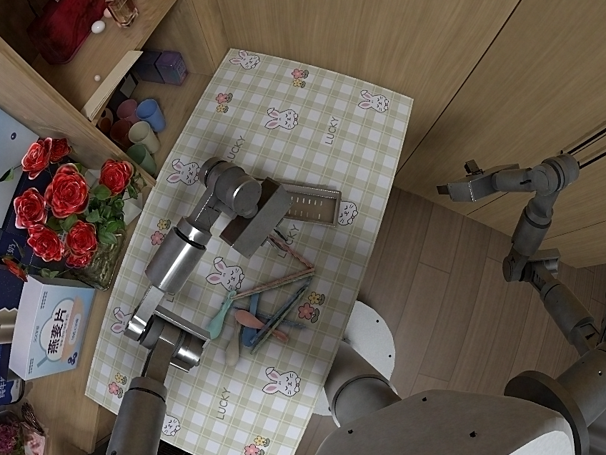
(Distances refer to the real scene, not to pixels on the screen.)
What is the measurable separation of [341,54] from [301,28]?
143 mm

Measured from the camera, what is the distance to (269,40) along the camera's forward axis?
2.968 feet

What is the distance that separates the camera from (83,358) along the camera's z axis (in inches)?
30.31

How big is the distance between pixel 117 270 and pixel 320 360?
2.056 ft

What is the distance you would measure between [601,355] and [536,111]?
28.53 inches

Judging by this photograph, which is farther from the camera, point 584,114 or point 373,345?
point 373,345

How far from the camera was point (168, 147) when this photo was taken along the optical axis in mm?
915

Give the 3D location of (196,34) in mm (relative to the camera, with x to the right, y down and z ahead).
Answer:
(-296, -552, 775)

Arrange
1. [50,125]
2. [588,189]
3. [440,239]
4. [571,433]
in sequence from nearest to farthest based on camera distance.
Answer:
[571,433] < [50,125] < [588,189] < [440,239]

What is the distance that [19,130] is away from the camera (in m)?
0.565

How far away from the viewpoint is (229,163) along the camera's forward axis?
50.8cm

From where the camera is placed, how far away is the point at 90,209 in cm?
62.8

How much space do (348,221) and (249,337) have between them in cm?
39.5

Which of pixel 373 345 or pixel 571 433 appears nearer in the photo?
pixel 571 433

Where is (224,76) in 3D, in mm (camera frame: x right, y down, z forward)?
(-247, -488, 948)

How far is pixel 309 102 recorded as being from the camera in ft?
3.043

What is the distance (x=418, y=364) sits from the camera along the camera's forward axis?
1.491 m

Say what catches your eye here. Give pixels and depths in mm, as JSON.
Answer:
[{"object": "red roses", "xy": [77, 206], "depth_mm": 506}, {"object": "red handbag", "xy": [66, 6], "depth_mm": 473}]
